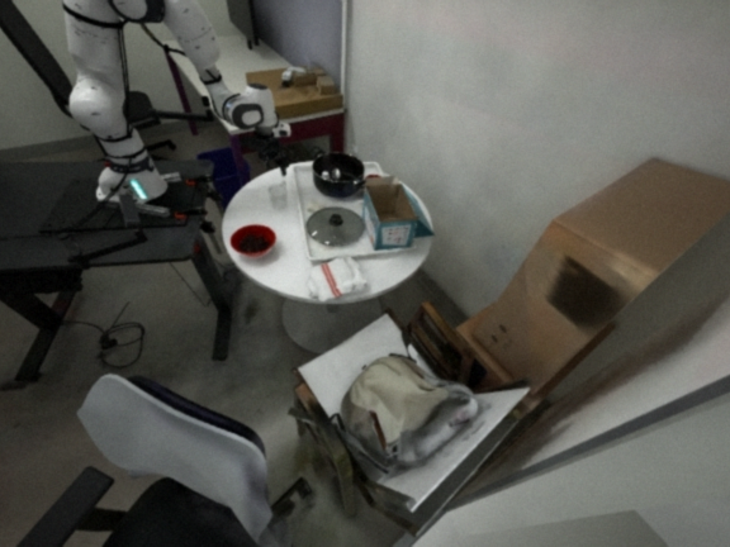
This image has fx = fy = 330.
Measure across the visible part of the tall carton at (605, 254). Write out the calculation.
Actual size ≈ 22.1 cm
Endpoints: (565, 211), (641, 292)
Size in the image = √((641 - 565)² + (292 - 211)²) = 111 px
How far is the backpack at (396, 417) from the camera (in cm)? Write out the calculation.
Actual size ≈ 31.9 cm
Endpoints: (361, 457), (433, 376)
Size in the image = √((433 - 361)² + (457 - 376)²) = 108 px
Depth = focal length × actual size / size in the image = 330 × 31.9 / 108 = 97.5 cm
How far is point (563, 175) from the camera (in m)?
1.221
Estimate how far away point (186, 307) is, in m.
1.956
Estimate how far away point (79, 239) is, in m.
1.134
